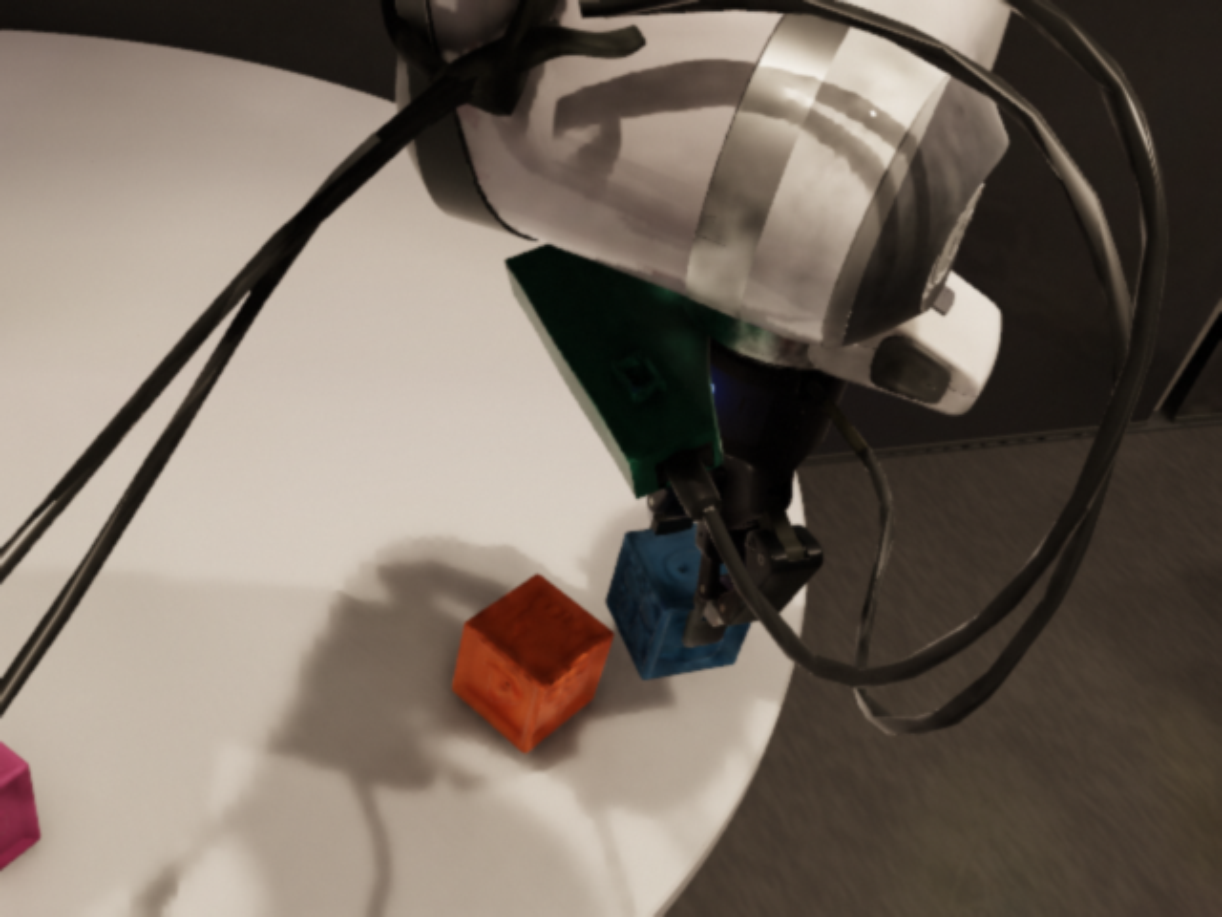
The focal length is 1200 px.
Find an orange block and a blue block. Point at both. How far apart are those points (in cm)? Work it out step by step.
Orange block: pixel (556, 667), depth ≈ 57.5 cm
Blue block: pixel (646, 562), depth ≈ 59.4 cm
Gap across the image ≈ 6.5 cm
Depth gap = 59.4 - 57.5 = 1.9 cm
Distance = √(gap across the image² + depth gap²) = √(6.5² + 1.9²) = 6.8 cm
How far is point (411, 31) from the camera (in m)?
0.320
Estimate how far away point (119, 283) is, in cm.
82.1
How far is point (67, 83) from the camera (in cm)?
101.9
